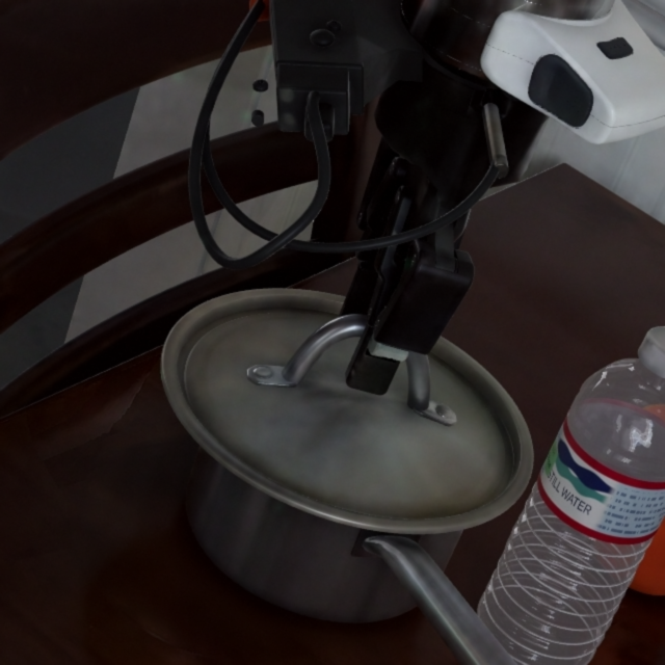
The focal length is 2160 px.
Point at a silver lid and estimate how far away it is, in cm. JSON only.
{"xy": [399, 446], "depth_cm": 104.8}
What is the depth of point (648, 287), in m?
1.46
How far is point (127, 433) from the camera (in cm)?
114.2
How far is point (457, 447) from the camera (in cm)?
106.8
